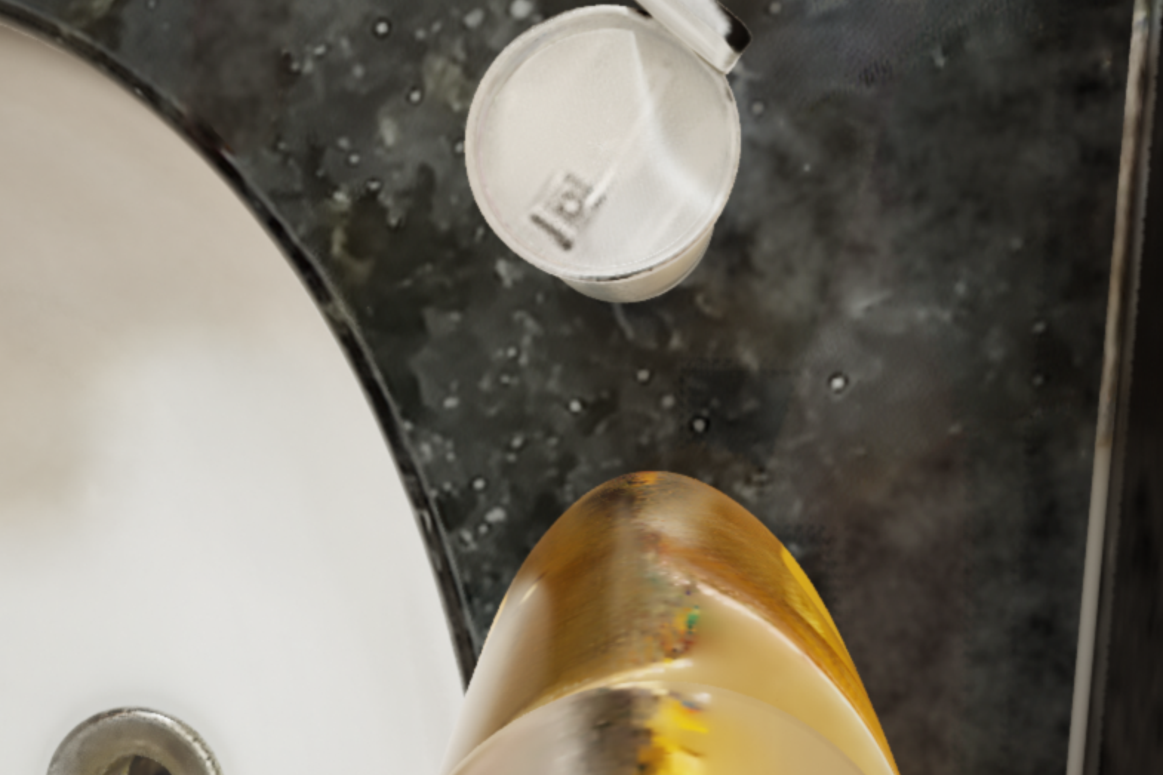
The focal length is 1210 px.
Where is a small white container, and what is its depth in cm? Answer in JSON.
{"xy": [560, 134], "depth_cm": 16.0}
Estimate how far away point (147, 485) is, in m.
0.367
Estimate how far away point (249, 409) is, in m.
0.348
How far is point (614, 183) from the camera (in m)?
0.160
